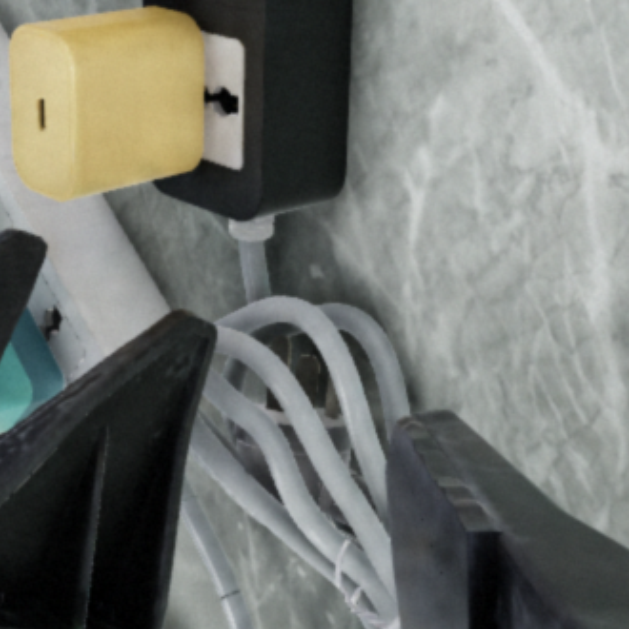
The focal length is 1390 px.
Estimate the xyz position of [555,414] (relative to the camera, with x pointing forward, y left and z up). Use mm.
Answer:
(342, -58, -24)

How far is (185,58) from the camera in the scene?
0.347 meters

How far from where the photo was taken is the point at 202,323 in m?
0.331

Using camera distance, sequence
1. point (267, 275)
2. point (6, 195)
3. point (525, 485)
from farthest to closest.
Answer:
point (6, 195) → point (267, 275) → point (525, 485)

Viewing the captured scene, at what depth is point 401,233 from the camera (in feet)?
1.191

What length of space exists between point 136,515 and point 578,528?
0.232 meters

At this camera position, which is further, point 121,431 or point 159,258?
point 159,258

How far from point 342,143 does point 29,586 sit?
13.7cm

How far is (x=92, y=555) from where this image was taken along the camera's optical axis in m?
0.311

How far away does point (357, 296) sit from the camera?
1.249 feet

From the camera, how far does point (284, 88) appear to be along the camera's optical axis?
34.5 centimetres

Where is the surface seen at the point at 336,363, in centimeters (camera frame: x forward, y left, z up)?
(36.1, -0.6, -1.2)

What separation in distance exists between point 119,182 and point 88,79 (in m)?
0.030

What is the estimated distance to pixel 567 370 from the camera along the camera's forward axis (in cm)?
33.6

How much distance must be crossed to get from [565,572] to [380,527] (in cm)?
25.8

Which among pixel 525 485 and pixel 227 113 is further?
pixel 227 113

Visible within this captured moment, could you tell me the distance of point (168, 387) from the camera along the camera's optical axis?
330 mm
